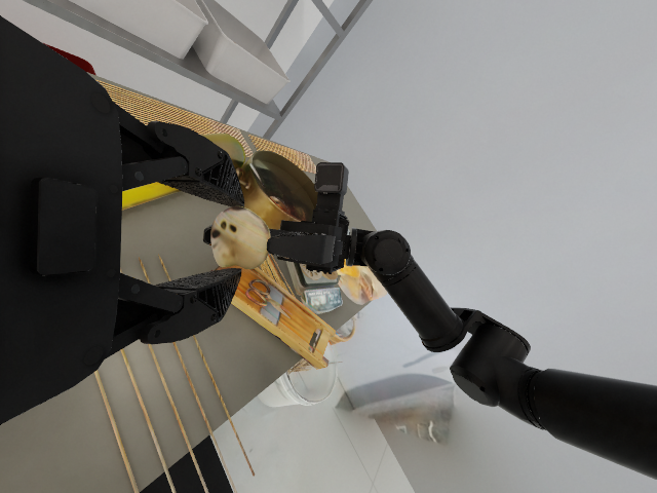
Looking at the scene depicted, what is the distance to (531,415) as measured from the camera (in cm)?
30.9

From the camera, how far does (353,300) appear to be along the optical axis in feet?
2.608

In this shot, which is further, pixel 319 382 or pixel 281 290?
pixel 319 382

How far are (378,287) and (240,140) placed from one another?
77.1 cm

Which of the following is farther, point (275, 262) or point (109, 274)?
point (275, 262)

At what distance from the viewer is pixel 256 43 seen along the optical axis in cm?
126.9

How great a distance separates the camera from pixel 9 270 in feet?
0.150

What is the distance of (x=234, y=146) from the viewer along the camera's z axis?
0.602 meters

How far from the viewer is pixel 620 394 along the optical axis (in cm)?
23.8

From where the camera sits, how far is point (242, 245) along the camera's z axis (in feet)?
0.593

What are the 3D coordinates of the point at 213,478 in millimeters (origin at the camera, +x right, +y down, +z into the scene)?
(-323, 647, 643)

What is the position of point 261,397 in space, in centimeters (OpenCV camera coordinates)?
(-32.3, 72.8, 110.7)

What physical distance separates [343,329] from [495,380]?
1040mm

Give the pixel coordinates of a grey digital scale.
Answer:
(330,296)

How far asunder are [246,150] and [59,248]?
875mm

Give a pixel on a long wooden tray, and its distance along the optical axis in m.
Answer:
(307, 320), 0.553 m

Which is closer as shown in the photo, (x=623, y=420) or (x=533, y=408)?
(x=623, y=420)

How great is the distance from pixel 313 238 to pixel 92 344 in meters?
0.148

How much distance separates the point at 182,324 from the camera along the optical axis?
0.114m
